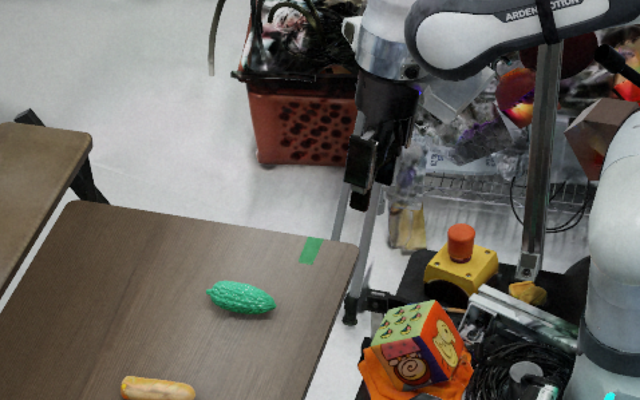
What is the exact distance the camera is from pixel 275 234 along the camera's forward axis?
2714 millimetres

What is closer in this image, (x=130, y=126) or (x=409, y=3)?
(x=409, y=3)

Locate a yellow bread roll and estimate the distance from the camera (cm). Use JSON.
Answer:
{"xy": [174, 395], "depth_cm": 243.0}

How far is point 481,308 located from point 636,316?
1.145 ft

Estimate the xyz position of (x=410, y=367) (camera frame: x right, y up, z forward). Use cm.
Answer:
(11.4, -21.1, 233.6)

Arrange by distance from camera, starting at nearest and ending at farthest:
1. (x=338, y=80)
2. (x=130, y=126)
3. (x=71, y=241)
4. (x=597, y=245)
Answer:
(x=597, y=245), (x=71, y=241), (x=338, y=80), (x=130, y=126)

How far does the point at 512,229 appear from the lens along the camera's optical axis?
3.76 meters

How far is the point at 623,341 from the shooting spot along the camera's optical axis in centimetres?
216.3

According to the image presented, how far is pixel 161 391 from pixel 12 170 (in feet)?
1.38

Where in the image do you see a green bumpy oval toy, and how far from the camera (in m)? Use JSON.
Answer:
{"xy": [249, 297], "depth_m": 2.552}

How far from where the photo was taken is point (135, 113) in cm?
409.9

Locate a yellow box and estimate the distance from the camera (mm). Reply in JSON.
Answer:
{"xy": [465, 258], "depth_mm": 2509}

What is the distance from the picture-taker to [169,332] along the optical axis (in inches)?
100.50

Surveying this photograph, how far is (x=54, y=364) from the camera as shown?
98.68 inches

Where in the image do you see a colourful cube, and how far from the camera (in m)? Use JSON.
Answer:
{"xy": [430, 339], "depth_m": 2.316}

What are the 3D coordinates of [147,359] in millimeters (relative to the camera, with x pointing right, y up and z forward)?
(-232, -215, 2512)

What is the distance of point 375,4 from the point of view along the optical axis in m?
2.06

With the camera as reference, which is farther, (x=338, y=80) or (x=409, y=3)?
(x=338, y=80)

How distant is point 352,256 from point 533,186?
0.31m

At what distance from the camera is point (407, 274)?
8.466 feet

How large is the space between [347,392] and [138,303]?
0.88 m
